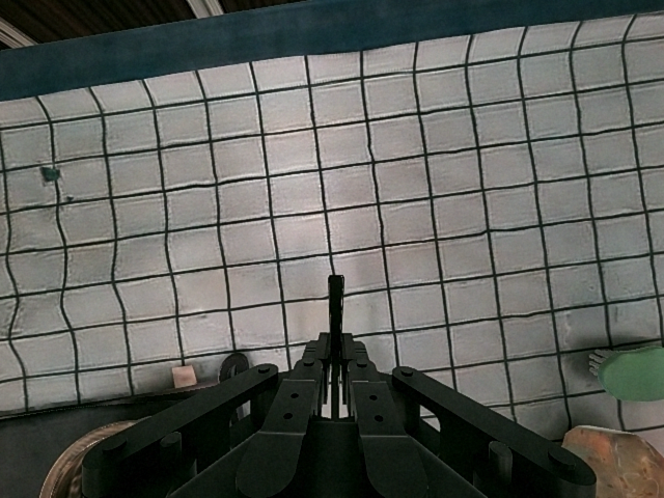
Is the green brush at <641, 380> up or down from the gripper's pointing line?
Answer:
down
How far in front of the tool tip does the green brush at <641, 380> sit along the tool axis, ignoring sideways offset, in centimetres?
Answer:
5.4 cm
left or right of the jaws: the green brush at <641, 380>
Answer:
right
